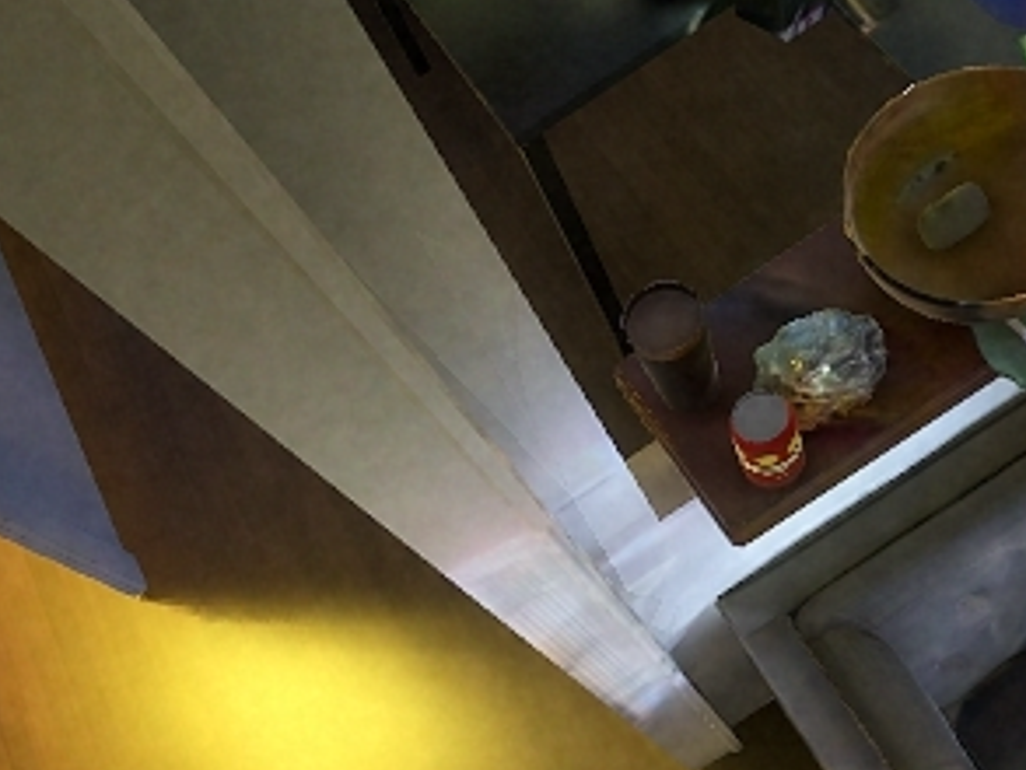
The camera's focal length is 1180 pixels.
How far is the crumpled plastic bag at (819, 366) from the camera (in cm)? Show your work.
Actual size ≈ 11.3 cm
Endpoints: (802, 319), (839, 419)
Size in the image = √((839 - 802)² + (419 - 319)²) = 107 px
Depth = focal length × actual size / size in the image = 1180 × 11.3 / 107 = 124.6 cm
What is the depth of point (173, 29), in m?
0.564
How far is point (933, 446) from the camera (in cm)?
159.4
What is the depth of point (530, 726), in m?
2.355
